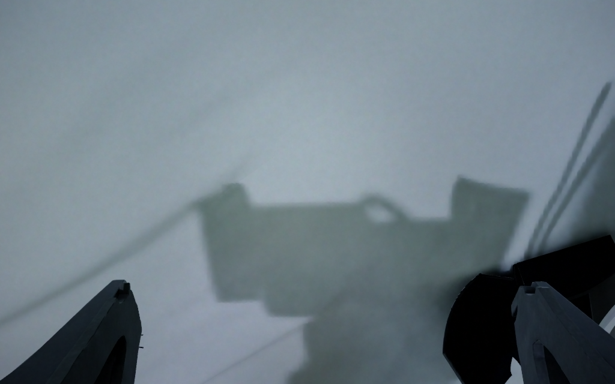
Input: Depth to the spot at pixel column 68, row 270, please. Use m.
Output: About 0.250 metres from the camera.
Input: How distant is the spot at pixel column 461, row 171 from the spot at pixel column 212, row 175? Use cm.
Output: About 10.8 centimetres, straight-line.
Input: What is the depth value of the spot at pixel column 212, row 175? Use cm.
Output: Looks like 23.0 centimetres.
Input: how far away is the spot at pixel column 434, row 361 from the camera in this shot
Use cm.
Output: Roughly 40.2 centimetres from the viewpoint.
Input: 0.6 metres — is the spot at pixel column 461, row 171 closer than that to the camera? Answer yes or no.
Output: Yes.
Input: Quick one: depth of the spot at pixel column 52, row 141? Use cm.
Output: Its depth is about 20.2 centimetres.
